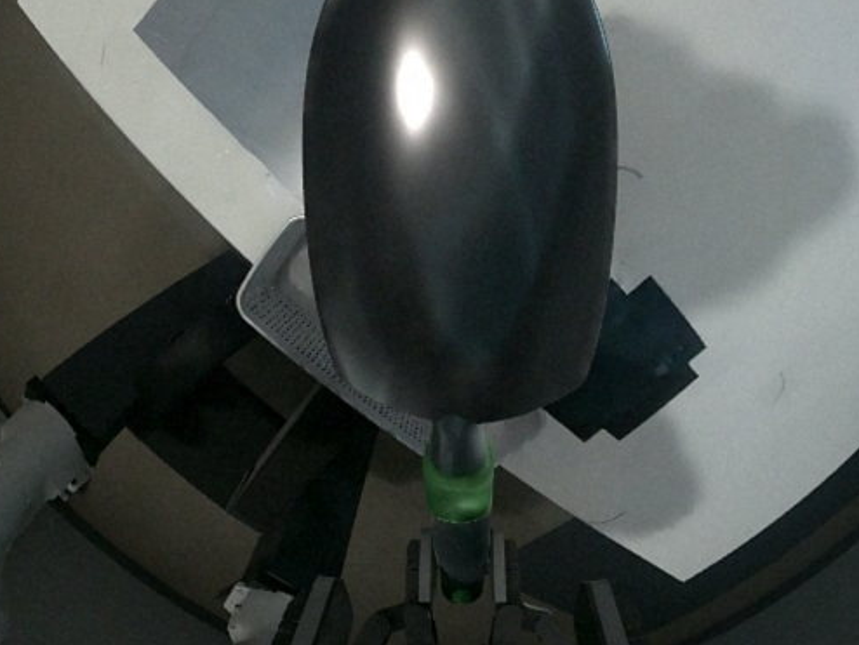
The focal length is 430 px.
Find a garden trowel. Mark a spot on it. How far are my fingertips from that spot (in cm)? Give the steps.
Where the fingertips would meet: pixel (462, 604), depth ≈ 10.2 cm
Garden trowel: pixel (452, 44), depth ≈ 6.8 cm
Forward = object depth − fingertip depth = 6.8 − 10.2 = -3.4 cm
Right of the fingertips ≈ 0.0 cm
Down from the fingertips ≈ -13.1 cm
Total distance = √(forward² + right² + down²) = √((-3.4)² + 0.0² + (-13.1)²) = 13.5 cm
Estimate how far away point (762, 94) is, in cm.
28.3
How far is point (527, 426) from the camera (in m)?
0.344
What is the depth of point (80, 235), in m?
1.060
